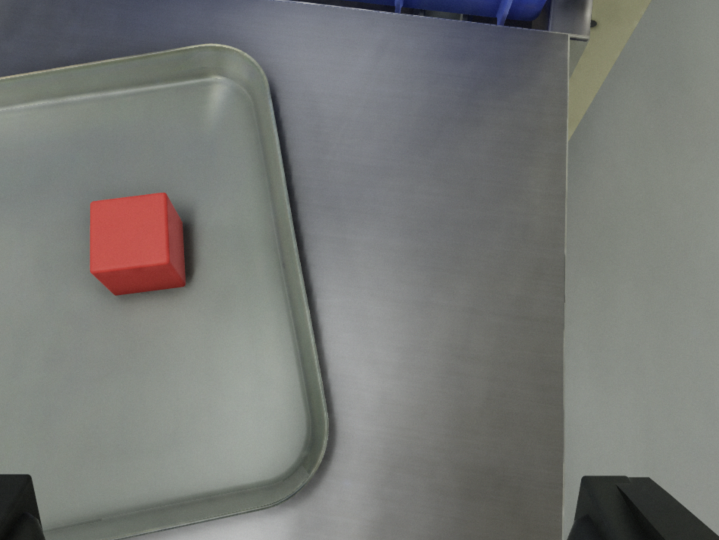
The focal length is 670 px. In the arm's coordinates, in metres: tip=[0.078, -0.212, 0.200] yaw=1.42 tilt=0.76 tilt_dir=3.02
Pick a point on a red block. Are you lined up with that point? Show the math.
Red block: pixel (132, 227)
Spot straight below the gripper: (335, 520)
Offset right in the picture ≈ -0.095 m
Offset up in the picture ≈ 0.129 m
Picture right, in the arm's axes = (cos(yaw), sin(yaw)) = (cos(1.42), sin(1.42)) = (0.150, 0.989)
Picture up, in the arm's axes = (-sin(yaw), cos(yaw)) = (-0.989, 0.150)
Move = offset right · picture right + offset up · picture up = -0.095 · (0.150, 0.989) + 0.129 · (-0.989, 0.150) = (-0.142, -0.075) m
New position = tip + move = (0.078, -0.212) + (-0.142, -0.075) = (-0.064, -0.287) m
Length of the move = √((-0.142)² + (-0.075)²) = 0.161 m
Lined up (within 0.02 m)? 0.161 ≥ 0.02, so no
